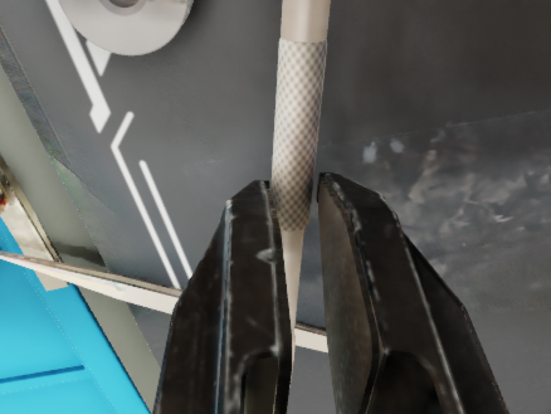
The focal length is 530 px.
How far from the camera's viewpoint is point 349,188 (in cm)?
9.2

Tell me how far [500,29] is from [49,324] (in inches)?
7.33

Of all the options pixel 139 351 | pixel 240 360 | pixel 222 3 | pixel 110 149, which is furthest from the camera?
pixel 139 351

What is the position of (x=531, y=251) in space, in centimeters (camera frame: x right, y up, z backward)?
(7.5, -1.3, -15.9)

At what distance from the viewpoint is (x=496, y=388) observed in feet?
0.207

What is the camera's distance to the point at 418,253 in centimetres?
8.1

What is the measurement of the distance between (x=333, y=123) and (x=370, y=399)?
0.086m

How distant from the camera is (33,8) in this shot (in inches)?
4.85

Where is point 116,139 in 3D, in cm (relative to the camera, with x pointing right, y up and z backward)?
(-4.3, 1.8, -14.2)

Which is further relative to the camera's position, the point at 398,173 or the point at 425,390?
the point at 398,173

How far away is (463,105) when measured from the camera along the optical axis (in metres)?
0.134

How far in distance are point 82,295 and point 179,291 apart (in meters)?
0.045

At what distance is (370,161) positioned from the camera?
5.65 inches

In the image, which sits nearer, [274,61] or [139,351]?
[274,61]

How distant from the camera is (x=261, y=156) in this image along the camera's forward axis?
5.65 inches

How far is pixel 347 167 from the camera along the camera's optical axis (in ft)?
0.475

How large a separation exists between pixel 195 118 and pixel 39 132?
4.3 centimetres
